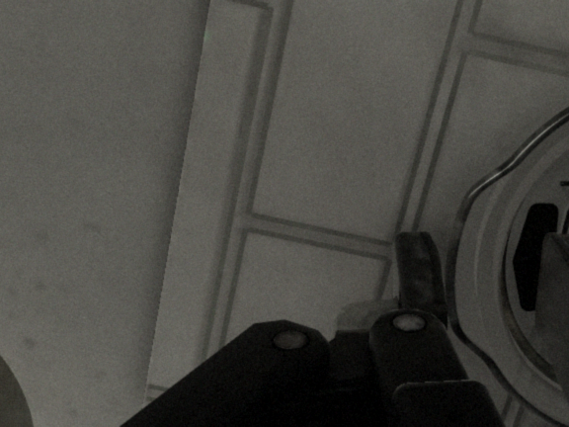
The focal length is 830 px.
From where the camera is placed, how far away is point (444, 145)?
175 mm

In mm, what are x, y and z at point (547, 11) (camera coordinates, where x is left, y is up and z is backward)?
(-53, 40, -163)

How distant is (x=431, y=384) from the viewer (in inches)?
4.05

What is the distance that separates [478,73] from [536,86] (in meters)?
0.01

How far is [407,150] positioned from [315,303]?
42 mm

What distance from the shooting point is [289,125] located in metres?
0.18

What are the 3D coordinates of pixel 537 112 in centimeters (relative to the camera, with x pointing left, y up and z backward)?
(-5.3, 2.1, -17.1)

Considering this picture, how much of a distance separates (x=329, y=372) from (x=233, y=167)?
2.70 inches

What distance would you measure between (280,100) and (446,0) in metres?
0.04

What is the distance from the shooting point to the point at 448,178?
177 mm

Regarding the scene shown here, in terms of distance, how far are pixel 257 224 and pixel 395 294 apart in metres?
0.04

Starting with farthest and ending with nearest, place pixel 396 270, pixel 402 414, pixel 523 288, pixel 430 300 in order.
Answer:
pixel 523 288, pixel 396 270, pixel 430 300, pixel 402 414

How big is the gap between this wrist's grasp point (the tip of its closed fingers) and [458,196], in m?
0.02

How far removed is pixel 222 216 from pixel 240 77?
32 mm

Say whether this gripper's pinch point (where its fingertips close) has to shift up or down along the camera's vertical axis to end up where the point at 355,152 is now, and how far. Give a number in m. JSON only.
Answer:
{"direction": "up", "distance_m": 0.026}

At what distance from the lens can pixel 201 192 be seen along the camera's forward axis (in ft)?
0.60

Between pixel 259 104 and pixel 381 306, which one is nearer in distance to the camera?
pixel 381 306

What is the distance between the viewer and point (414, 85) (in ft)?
0.56

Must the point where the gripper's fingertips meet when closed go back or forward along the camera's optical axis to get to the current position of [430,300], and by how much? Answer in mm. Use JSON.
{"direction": "back", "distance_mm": 34}

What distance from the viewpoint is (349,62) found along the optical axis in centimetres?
17.0

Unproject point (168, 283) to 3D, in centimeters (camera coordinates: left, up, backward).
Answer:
(2.7, -1.6, -19.2)

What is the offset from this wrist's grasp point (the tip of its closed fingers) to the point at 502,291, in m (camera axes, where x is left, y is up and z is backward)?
(-0.008, -0.005, -0.015)

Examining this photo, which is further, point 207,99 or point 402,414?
point 207,99

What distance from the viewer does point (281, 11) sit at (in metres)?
0.17

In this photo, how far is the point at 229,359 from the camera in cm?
11.7

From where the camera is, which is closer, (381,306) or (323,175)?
(381,306)

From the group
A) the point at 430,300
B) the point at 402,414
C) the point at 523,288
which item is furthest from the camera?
the point at 523,288
